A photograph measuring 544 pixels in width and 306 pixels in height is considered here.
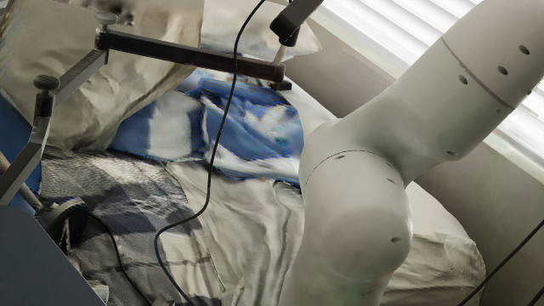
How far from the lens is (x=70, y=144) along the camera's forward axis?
2.452 metres

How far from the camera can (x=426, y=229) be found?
247.7cm

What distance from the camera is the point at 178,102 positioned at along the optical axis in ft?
8.309

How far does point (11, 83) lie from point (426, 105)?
4.083 feet

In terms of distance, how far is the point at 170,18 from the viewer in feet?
8.061

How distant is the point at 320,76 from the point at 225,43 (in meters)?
0.413

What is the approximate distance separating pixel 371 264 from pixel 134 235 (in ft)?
2.883

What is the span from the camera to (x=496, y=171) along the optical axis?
2652mm

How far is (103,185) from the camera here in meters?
2.306

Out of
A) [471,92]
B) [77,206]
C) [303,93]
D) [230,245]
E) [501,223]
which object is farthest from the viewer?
[303,93]

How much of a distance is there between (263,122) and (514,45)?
125.2 cm

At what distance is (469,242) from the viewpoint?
246.5cm

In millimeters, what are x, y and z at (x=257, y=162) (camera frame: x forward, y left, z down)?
(2493, 26, 18)

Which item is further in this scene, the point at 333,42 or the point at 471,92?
the point at 333,42

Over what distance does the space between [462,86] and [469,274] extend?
1.146 metres

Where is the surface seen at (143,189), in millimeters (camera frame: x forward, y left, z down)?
(2331, 221, 63)

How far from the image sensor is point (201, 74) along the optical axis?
2815mm

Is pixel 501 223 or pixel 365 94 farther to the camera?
pixel 365 94

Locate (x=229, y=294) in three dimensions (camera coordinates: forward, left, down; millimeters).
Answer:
(2186, 68, 228)

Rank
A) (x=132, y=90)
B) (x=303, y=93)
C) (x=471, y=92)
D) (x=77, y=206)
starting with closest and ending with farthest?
(x=471, y=92) < (x=77, y=206) < (x=132, y=90) < (x=303, y=93)

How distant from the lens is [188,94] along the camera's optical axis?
263.3 centimetres

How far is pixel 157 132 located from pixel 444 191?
655 mm

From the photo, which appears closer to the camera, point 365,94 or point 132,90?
point 132,90
